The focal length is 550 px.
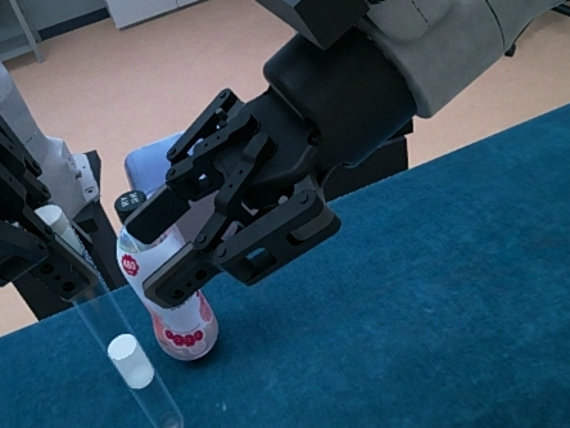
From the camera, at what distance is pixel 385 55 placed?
0.267 meters

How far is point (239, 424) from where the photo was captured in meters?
0.539

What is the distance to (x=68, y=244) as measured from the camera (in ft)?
0.891

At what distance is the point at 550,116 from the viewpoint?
32.38 inches

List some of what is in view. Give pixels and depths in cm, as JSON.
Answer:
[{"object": "transparent tube", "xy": [125, 339], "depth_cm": 32.7}]

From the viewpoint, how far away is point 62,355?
2.105 feet

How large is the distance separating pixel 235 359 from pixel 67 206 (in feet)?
1.238

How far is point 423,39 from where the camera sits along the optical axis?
10.05 inches

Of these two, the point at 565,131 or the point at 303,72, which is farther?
the point at 565,131

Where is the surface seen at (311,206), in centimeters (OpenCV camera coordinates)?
(1.1, -0.4, 24.8)

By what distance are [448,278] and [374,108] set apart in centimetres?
40.5

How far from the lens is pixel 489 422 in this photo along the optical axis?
50.4 centimetres

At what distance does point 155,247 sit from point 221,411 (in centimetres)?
18.3

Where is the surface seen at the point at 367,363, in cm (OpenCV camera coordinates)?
(8.2, 14.8, 56.7)

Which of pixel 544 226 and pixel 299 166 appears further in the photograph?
pixel 544 226

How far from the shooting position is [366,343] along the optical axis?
585mm

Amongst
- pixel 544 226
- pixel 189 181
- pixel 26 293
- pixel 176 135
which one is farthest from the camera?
pixel 176 135

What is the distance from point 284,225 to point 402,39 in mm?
100
